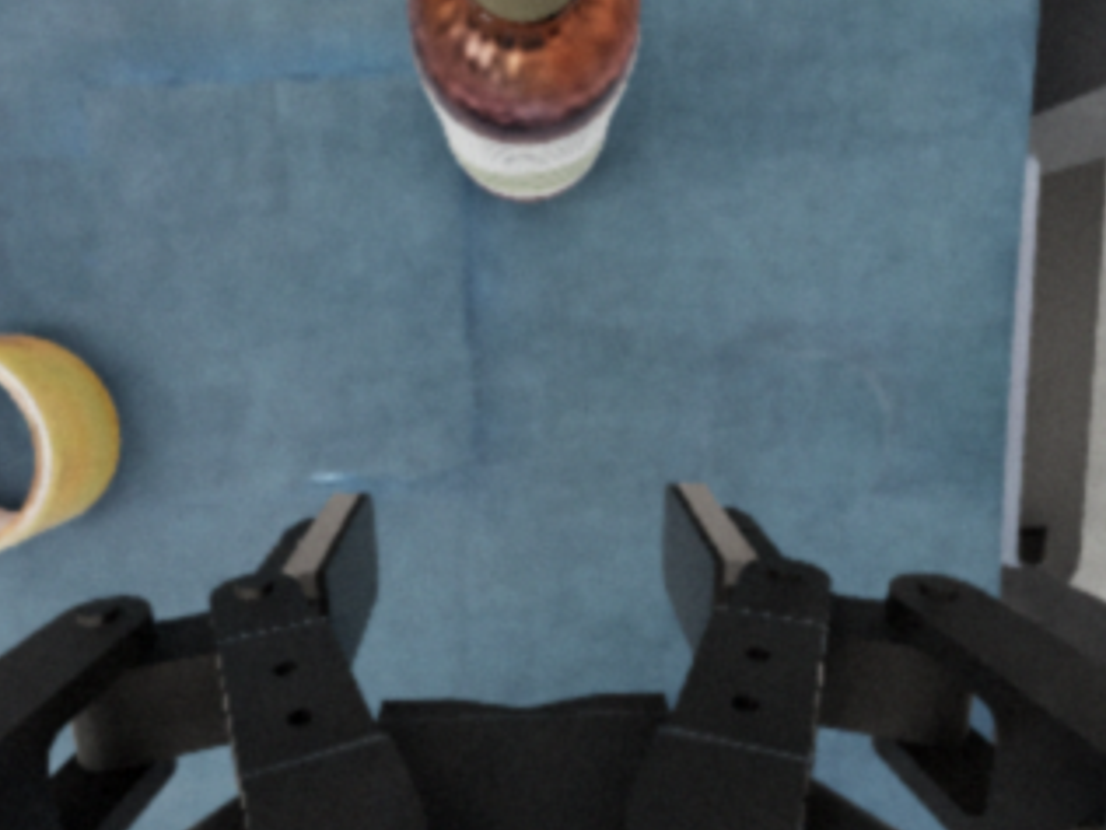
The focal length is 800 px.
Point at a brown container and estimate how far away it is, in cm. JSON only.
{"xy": [537, 138], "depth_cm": 23.4}
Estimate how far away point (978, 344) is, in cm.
36.7
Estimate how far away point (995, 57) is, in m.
0.349
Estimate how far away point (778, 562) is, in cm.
11.1
